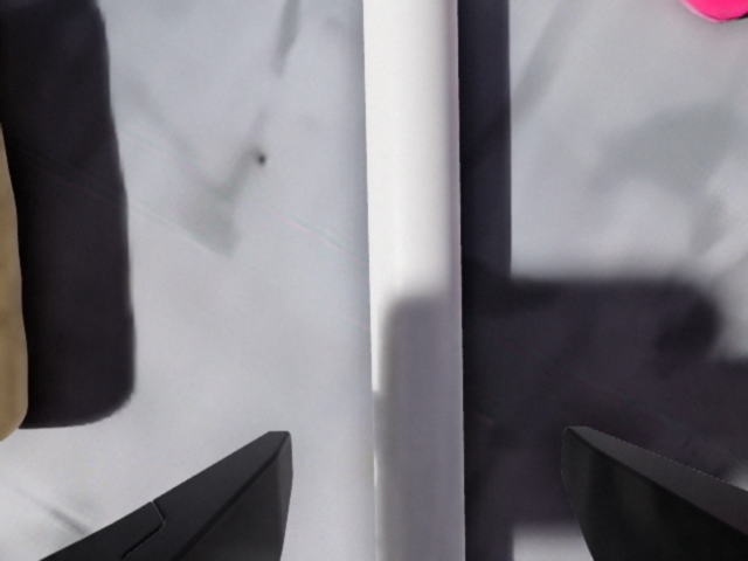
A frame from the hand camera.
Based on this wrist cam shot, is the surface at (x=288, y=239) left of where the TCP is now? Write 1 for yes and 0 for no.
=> 1
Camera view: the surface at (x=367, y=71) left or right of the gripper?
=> Easy: left.
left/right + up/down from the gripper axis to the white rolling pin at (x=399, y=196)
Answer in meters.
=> Move the gripper 0.005 meters to the left and 0.048 meters up.
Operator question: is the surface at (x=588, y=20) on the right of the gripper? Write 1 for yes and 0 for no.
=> 1
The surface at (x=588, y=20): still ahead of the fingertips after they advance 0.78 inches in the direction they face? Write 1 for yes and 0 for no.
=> 1
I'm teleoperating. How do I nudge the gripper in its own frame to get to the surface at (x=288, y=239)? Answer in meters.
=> In the gripper's frame, the offset from the fingertips to the surface at (x=288, y=239) is 0.030 meters to the left, 0.038 meters up and 0.034 meters forward.
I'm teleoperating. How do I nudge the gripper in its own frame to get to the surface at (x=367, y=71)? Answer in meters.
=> Using the gripper's own axes, the move from the fingertips to the surface at (x=367, y=71) is 0.011 meters to the left, 0.074 meters up and 0.025 meters forward.
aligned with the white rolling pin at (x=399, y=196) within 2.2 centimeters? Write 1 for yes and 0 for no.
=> 0
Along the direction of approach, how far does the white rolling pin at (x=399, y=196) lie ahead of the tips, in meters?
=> 0.016 meters.
